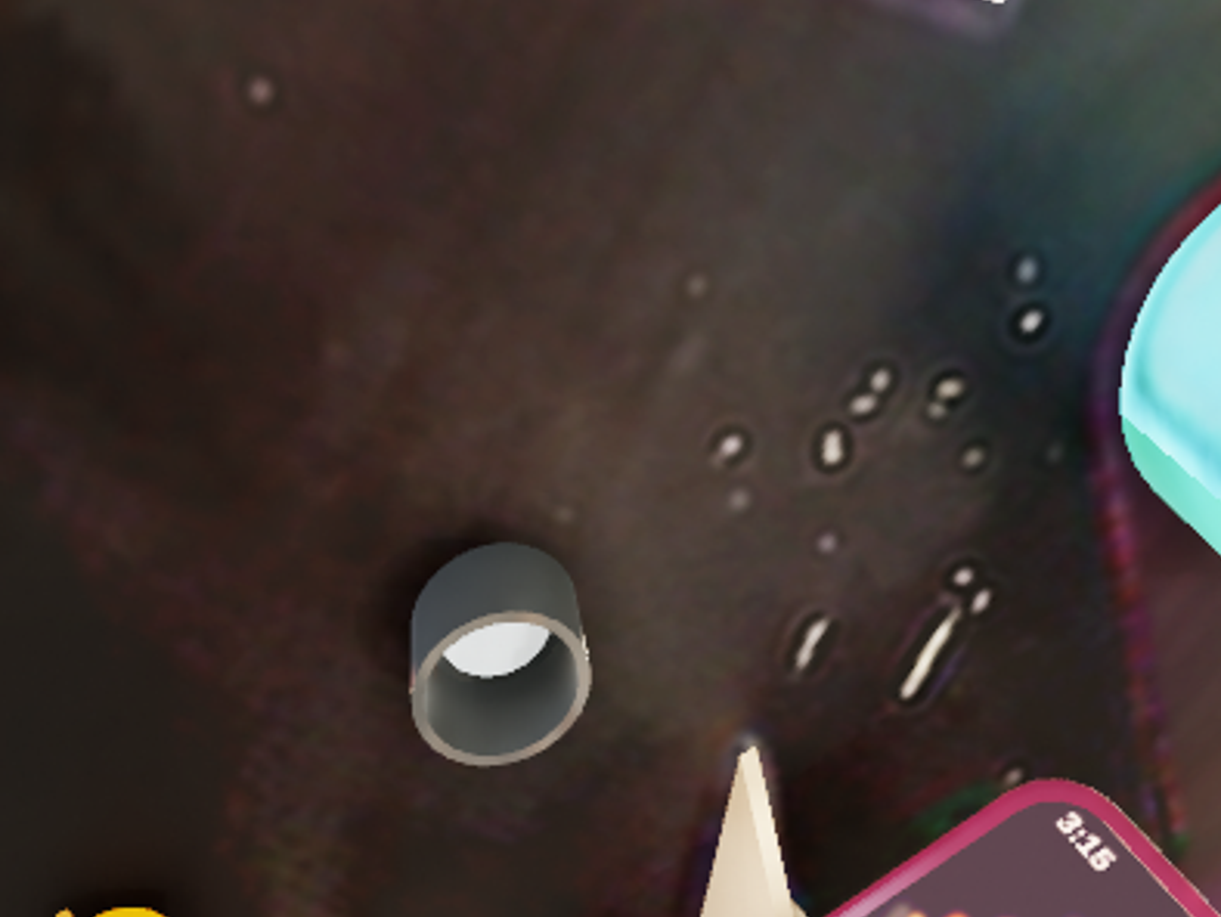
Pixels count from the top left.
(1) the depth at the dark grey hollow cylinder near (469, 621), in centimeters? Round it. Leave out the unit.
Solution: 16
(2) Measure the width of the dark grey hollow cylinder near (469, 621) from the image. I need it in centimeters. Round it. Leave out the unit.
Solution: 2
